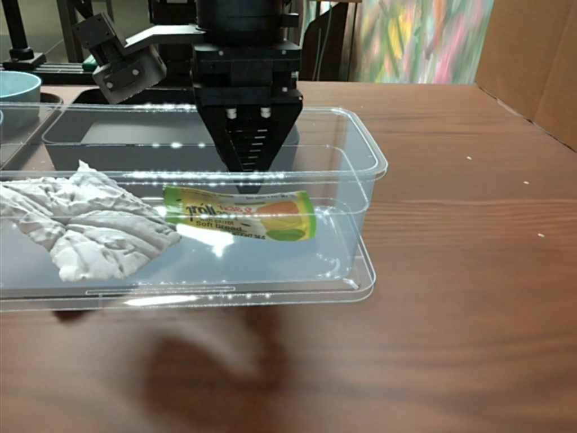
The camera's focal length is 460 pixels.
What is the distance between the camera and the white crumpled tissue at column 74, row 277, in centimetres? Digits only.

32.6

Q: distance between the white crumpled tissue at column 74, row 277 and the spot at column 218, row 1, in centimetres? Digits only.

20.9

I'm trying to figure out if the spot at column 354, row 410 or the spot at column 376, row 325 is closer to the camera. Which?

spot at column 354, row 410

depth from camera for the spot at column 507, row 413
Give it in centimetres. Digits only.

27.9

How far is the spot at column 448, row 385 from me, looking through this camera, in centimetres? Digits only.

29.4

